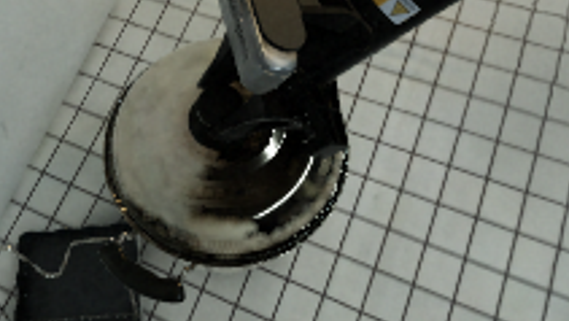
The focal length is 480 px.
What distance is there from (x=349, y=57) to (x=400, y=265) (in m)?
0.319

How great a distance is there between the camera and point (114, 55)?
1.999 ft

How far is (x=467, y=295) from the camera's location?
0.560 meters

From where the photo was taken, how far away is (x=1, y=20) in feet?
1.340

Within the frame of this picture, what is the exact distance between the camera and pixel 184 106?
39.8 centimetres

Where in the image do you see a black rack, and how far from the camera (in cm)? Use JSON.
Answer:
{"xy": [68, 287], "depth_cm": 49.9}

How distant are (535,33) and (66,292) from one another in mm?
636

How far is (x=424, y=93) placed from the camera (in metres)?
0.638

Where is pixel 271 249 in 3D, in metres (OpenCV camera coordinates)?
(-0.018, 0.073, 0.412)

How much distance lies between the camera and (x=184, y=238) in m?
0.389

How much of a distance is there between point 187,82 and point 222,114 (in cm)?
6.5

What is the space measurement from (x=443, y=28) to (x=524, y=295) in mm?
320

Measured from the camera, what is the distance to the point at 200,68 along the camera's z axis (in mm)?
418

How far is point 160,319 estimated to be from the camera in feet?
1.658

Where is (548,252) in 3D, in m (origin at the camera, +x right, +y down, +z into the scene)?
(0.252, 0.093, 0.587)
